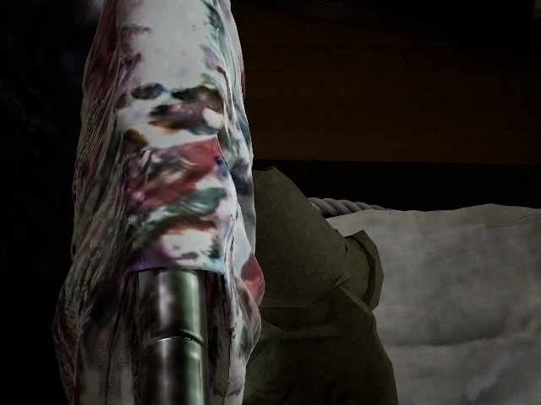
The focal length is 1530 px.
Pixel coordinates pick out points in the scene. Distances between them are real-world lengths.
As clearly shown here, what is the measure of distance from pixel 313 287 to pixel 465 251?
0.954ft

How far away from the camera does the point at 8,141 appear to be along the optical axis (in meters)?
0.776

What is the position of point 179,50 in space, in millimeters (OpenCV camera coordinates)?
(-33, -56, 555)

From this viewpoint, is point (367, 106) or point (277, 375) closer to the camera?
point (277, 375)

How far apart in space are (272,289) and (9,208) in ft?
0.522

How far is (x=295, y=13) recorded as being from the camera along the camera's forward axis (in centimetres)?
199.0

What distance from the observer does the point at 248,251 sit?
57.3 centimetres

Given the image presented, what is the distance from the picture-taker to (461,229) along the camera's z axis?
1.037m

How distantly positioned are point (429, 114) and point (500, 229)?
2.831ft

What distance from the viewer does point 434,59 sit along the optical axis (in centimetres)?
194.6

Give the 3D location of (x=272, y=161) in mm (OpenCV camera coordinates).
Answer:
(2, -30, 1129)

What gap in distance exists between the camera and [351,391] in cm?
75.6

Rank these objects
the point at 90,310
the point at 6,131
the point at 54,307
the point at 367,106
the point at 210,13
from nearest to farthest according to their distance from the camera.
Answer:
the point at 90,310 → the point at 210,13 → the point at 6,131 → the point at 54,307 → the point at 367,106

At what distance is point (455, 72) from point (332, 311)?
122.4cm

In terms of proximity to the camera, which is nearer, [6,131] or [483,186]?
[6,131]

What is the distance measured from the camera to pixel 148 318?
0.473 m

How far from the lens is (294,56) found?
1926mm

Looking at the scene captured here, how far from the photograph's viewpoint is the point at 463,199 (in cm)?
111.7

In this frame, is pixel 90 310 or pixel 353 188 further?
pixel 353 188

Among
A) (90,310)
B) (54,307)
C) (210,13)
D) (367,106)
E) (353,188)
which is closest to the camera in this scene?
(90,310)

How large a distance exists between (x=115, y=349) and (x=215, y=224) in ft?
0.184

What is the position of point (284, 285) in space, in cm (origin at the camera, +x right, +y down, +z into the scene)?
(0.7, 4.0, 73.7)

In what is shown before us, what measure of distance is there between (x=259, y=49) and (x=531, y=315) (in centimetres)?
103.1
